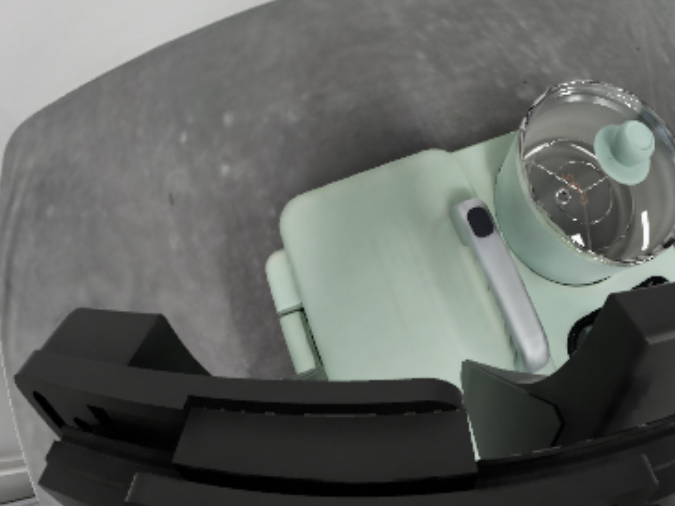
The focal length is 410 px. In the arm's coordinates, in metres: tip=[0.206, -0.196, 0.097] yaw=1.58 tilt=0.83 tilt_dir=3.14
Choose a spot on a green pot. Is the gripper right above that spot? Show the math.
Green pot: pixel (512, 217)
Going straight down, the gripper lands at: (392, 364)
Gap right in the picture ≈ 0.102 m
Gap up in the picture ≈ 0.107 m
Picture right, in the arm's axes = (cos(yaw), sin(yaw)) = (cos(1.58), sin(1.58)) = (-0.009, 1.000)
Picture up, in the arm's axes = (-sin(yaw), cos(yaw)) = (-1.000, -0.009)
Move = gap right × picture right + gap up × picture up = 0.102 × (-0.009, 1.000) + 0.107 × (-1.000, -0.009) = (-0.108, 0.101) m
Goal = tip + move = (0.206, -0.196) + (-0.108, 0.101) = (0.098, -0.095) m
Length of the move = √((-0.108)² + 0.101²) = 0.148 m
Lined up (within 0.02 m)? 0.148 ≥ 0.02, so no
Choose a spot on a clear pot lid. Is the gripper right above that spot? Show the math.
Clear pot lid: pixel (616, 149)
Going straight down, the gripper lands at: (392, 364)
Gap right in the picture ≈ 0.162 m
Gap up in the picture ≈ 0.126 m
Picture right, in the arm's axes = (cos(yaw), sin(yaw)) = (cos(1.58), sin(1.58)) = (-0.009, 1.000)
Picture up, in the arm's axes = (-sin(yaw), cos(yaw)) = (-1.000, -0.009)
Move = gap right × picture right + gap up × picture up = 0.162 × (-0.009, 1.000) + 0.126 × (-1.000, -0.009) = (-0.127, 0.161) m
Goal = tip + move = (0.206, -0.196) + (-0.127, 0.161) = (0.079, -0.035) m
Length of the move = √((-0.127)² + 0.161²) = 0.205 m
Lined up (within 0.02 m)? 0.205 ≥ 0.02, so no
